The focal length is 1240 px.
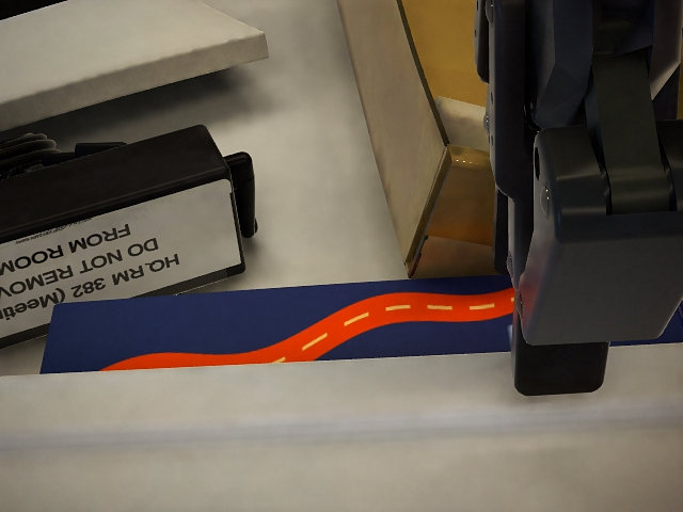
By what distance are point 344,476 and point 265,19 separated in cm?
31.3

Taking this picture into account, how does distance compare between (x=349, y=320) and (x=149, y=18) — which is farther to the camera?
(x=149, y=18)

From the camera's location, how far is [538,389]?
0.946 ft

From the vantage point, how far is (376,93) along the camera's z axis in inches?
16.37

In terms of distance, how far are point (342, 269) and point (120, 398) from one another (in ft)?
0.44

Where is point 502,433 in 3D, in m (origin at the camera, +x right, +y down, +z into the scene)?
(0.040, 0.044, 0.305)

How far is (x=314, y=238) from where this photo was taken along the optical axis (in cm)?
44.6

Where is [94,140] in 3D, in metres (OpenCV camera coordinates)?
(-0.100, -0.047, 0.502)

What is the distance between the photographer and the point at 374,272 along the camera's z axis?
0.43 m

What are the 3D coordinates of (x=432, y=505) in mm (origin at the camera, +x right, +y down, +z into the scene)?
(22, 59, 291)

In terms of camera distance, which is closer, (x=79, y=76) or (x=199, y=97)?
(x=79, y=76)

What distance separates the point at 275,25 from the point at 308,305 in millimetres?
240

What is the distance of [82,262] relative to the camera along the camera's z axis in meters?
0.40

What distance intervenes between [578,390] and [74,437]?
0.12 meters

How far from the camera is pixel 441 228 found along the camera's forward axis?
349 mm

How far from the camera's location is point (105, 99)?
1.562ft

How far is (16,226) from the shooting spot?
38.7 centimetres

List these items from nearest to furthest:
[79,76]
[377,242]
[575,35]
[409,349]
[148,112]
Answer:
[575,35]
[409,349]
[377,242]
[79,76]
[148,112]

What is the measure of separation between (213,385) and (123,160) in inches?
4.75

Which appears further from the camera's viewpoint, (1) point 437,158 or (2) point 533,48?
(1) point 437,158

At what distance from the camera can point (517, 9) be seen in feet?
0.73

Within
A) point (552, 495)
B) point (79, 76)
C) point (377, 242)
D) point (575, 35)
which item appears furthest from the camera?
point (79, 76)

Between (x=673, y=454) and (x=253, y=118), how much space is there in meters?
0.26
